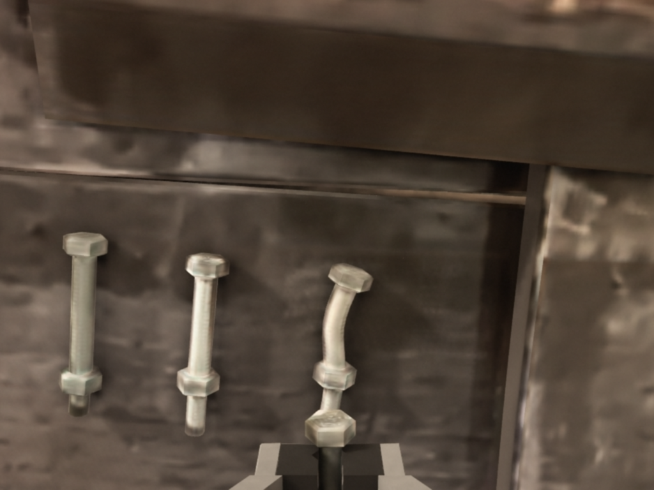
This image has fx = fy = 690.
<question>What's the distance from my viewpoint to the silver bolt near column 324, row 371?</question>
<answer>22.4 cm.</answer>
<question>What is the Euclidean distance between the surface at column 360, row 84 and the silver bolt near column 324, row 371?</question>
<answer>9.4 cm.</answer>
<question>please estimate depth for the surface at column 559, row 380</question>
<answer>21.5 cm.</answer>
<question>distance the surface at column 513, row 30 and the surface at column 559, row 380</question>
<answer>10.9 cm.</answer>
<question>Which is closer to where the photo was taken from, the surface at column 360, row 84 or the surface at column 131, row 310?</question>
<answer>The surface at column 360, row 84.</answer>
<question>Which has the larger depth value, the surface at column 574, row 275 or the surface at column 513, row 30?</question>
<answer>The surface at column 574, row 275.</answer>
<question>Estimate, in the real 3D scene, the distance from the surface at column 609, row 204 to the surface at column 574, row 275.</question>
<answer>2.3 cm.</answer>
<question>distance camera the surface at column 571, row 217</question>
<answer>20.4 cm.</answer>
